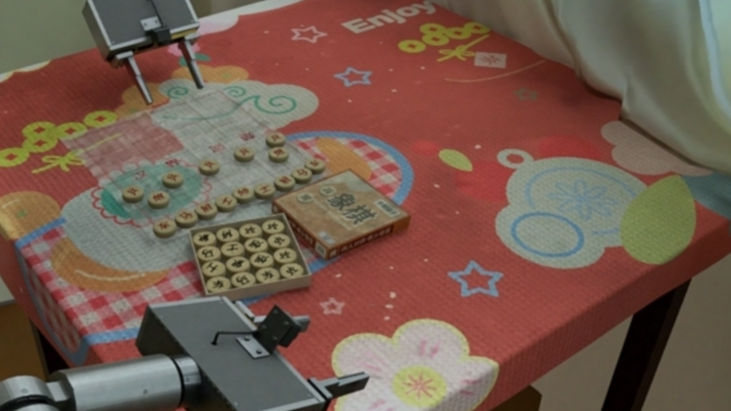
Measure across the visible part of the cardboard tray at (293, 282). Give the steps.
Actual span: about 12.3 cm
Edge pixels: (197, 267), (299, 247)
Apparent span = sqrt((299 - 197)^2 + (267 - 247)^2) = 104 px
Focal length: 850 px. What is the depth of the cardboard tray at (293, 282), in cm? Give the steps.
Distance = focal length * actual span / apparent span = 850 * 12.3 / 104 = 100.5 cm
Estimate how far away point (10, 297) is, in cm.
201.4
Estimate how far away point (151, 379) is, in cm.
63.1
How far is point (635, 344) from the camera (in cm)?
137.3
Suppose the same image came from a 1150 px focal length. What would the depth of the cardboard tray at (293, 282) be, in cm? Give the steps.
Distance = focal length * actual span / apparent span = 1150 * 12.3 / 104 = 136.0 cm
